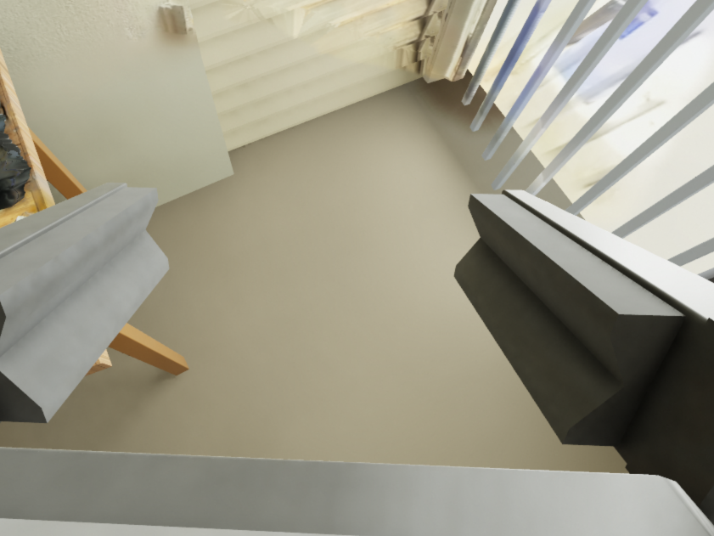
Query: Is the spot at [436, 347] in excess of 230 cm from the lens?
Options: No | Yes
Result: No
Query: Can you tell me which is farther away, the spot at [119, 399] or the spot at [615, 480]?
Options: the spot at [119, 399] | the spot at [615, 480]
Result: the spot at [119, 399]
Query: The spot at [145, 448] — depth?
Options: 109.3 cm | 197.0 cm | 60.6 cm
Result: 109.3 cm
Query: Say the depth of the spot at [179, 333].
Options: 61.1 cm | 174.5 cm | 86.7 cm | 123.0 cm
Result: 123.0 cm
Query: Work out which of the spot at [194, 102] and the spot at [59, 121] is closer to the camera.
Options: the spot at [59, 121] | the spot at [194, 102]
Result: the spot at [59, 121]
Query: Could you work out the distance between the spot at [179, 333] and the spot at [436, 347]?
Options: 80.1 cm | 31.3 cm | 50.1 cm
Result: 80.1 cm
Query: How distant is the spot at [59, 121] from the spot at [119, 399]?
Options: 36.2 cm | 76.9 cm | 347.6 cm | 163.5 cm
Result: 76.9 cm
